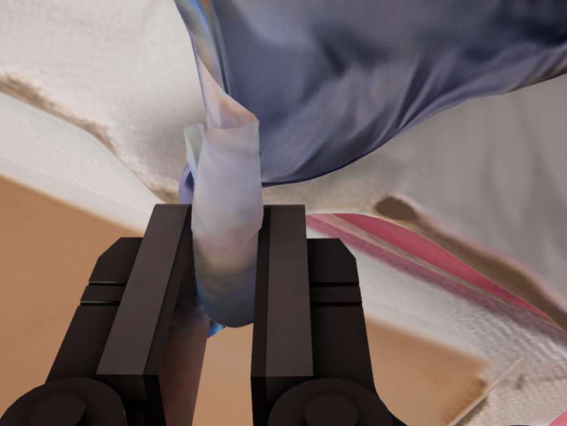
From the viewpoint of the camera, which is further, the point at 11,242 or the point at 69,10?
the point at 11,242

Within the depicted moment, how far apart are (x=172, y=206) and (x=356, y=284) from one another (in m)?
0.030

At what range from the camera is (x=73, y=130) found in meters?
0.217

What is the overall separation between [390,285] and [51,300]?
0.131 m

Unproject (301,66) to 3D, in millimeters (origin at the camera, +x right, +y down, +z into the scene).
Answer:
(4, -33, 152)

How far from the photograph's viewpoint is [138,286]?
0.271 feet

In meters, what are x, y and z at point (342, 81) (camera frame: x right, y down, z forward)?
(0.014, -0.031, 0.158)

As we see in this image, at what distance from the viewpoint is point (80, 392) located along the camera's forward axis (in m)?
0.067

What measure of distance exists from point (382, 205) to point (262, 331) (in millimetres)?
135

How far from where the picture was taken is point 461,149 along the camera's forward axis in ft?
0.623

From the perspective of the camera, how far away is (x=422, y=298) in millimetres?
254

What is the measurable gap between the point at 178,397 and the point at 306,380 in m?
0.020

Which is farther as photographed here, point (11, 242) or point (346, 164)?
point (11, 242)

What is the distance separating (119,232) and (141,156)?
5.8 cm

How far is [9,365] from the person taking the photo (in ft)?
0.922

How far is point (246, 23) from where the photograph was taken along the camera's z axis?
0.143 meters

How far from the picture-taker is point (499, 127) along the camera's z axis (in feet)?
0.606

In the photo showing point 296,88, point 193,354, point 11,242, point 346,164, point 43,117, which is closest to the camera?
point 193,354

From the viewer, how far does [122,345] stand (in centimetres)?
7.4

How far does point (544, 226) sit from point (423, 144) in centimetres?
4.5

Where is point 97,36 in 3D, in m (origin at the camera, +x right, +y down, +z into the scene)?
(-0.047, -0.044, 0.171)

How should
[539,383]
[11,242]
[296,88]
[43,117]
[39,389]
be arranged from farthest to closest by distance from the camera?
[539,383]
[11,242]
[43,117]
[296,88]
[39,389]

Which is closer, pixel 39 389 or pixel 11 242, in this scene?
pixel 39 389
